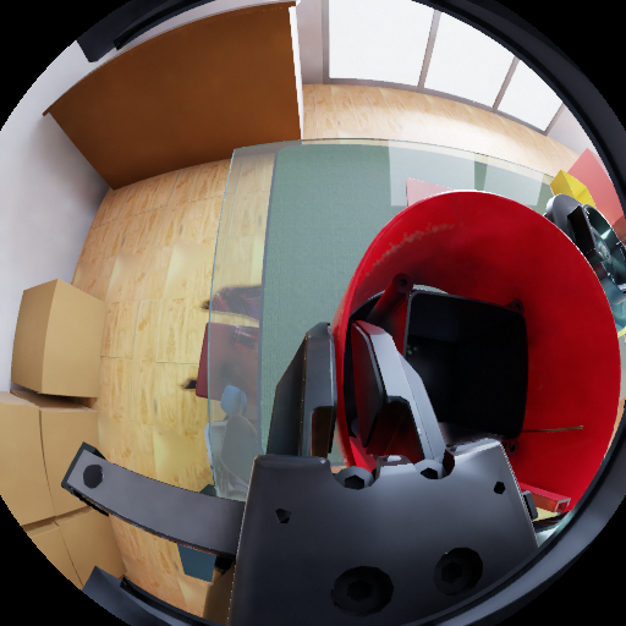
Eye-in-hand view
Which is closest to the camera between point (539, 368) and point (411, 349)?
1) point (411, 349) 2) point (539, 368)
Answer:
2)
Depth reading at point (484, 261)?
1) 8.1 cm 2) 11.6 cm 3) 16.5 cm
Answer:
3)
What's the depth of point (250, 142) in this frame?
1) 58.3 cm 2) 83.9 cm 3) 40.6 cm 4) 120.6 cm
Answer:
4)
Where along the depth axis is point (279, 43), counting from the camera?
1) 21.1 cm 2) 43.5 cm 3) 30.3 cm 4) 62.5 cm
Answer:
4)
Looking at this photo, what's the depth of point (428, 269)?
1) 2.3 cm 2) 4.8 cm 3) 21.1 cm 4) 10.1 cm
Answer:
3)
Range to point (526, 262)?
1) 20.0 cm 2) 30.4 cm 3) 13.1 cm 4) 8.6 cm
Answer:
3)
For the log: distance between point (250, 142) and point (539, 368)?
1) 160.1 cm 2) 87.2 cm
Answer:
1)
